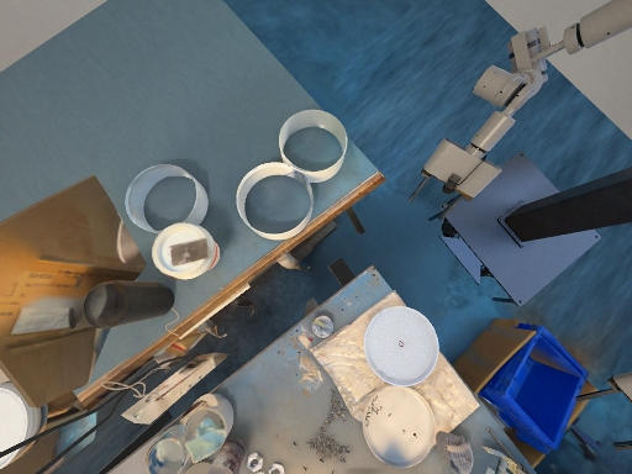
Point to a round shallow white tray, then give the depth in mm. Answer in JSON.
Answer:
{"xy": [404, 361], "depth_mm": 570}

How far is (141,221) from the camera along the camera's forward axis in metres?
0.609

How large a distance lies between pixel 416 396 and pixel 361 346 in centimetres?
16.8

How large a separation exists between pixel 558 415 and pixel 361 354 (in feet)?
3.871

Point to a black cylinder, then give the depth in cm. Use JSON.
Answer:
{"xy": [114, 301], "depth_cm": 47.2}

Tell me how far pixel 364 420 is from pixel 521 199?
1286mm

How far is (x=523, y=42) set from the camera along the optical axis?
638mm

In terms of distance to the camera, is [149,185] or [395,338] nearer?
[395,338]

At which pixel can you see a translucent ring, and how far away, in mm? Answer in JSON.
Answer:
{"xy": [131, 204], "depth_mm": 600}

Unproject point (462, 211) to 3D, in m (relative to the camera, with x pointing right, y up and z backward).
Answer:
(0.724, 0.125, -1.189)

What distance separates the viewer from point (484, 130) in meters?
0.573

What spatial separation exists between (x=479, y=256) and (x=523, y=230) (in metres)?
0.218

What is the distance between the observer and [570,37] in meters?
0.584

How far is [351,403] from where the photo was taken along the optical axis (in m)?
0.566

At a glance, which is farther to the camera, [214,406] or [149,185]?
[149,185]

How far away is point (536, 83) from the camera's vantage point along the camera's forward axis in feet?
1.896

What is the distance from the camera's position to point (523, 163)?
1.244m

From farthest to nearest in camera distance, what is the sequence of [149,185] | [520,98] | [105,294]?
[149,185], [520,98], [105,294]

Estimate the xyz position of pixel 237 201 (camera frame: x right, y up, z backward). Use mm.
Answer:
(-192, 86, -588)

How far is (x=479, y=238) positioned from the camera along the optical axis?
116.6cm
